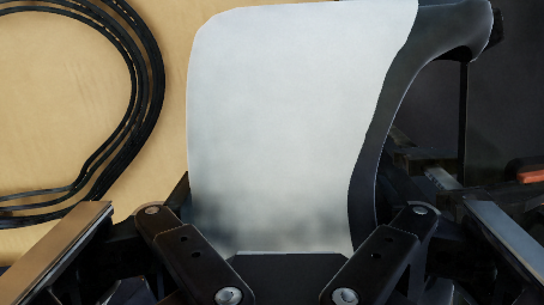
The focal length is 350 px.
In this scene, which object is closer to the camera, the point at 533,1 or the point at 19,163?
the point at 533,1

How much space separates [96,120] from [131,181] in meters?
0.061

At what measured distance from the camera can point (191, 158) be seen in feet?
0.457

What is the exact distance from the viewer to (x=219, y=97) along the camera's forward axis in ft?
0.424

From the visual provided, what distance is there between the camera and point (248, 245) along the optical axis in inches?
5.51

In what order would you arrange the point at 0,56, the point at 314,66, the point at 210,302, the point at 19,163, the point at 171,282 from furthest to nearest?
the point at 19,163, the point at 0,56, the point at 314,66, the point at 171,282, the point at 210,302

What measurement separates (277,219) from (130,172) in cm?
21.8

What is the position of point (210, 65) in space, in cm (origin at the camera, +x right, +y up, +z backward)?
(-2.3, 3.4, -13.2)

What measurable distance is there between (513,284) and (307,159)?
0.071m

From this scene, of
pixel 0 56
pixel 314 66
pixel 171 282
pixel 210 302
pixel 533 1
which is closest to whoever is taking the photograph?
pixel 210 302

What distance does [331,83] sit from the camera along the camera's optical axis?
127 millimetres

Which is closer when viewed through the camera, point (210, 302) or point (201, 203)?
point (210, 302)

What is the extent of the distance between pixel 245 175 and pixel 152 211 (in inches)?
1.35

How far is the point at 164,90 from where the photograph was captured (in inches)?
11.16

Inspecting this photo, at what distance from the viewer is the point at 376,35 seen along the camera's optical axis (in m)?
0.127

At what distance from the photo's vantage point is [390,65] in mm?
126

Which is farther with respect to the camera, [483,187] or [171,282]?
[483,187]

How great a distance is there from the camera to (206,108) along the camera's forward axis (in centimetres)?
13.1

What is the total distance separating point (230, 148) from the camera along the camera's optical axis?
0.130 meters

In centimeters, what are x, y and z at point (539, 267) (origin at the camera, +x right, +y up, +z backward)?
(6.7, -2.8, -8.7)

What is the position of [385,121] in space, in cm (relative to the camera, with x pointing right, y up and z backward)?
(4.3, 1.2, -13.0)

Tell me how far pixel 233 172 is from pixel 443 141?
1.137 m

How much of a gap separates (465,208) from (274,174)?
0.221 ft
